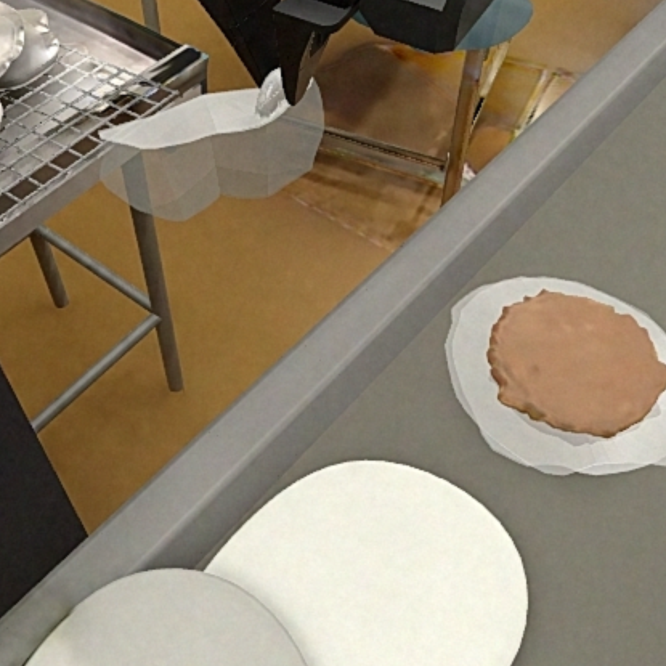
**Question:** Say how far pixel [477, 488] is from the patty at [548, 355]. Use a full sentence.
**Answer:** The segment joining pixel [477, 488] and the patty at [548, 355] has a length of 82 mm.

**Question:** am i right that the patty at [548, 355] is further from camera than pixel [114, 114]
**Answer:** no

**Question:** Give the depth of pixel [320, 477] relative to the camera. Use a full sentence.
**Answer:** Seen from the camera, pixel [320, 477] lies at a depth of 393 mm.

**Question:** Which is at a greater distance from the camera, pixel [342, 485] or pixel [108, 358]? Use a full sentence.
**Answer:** As for pixel [342, 485] and pixel [108, 358], the farther away is pixel [108, 358].

